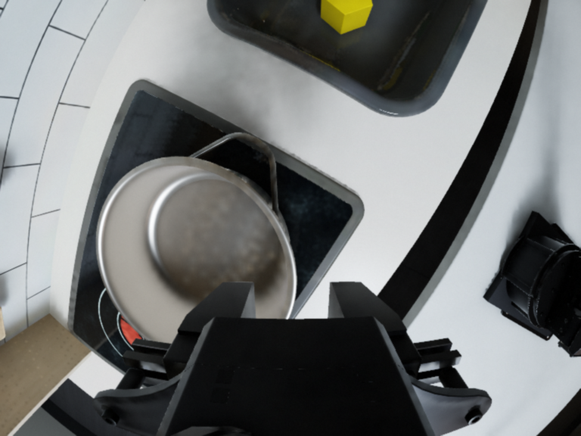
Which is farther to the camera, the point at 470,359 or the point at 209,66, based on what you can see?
the point at 470,359

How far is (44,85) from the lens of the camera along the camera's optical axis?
12.3 centimetres

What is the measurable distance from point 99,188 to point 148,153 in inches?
2.27

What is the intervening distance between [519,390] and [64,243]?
0.731m

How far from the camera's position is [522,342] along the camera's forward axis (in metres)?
0.316

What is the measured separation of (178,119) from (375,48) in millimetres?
176

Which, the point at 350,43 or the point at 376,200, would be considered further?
the point at 350,43

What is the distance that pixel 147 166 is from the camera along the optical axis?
0.129 metres

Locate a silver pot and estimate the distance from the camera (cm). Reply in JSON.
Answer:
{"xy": [216, 213], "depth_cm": 18.5}

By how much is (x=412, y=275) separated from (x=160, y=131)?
780 mm

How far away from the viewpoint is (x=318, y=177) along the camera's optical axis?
0.575 feet

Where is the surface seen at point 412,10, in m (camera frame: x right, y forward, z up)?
(0.114, 0.197, 0.193)

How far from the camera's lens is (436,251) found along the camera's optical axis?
0.748 meters

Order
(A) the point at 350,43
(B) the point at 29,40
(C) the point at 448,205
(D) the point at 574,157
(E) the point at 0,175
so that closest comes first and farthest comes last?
(B) the point at 29,40
(E) the point at 0,175
(A) the point at 350,43
(D) the point at 574,157
(C) the point at 448,205

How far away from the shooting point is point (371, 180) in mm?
177

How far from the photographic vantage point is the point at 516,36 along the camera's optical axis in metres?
0.140

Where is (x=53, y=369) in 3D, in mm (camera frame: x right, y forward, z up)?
(-241, 185, -154)

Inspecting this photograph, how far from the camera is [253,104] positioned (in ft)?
0.566
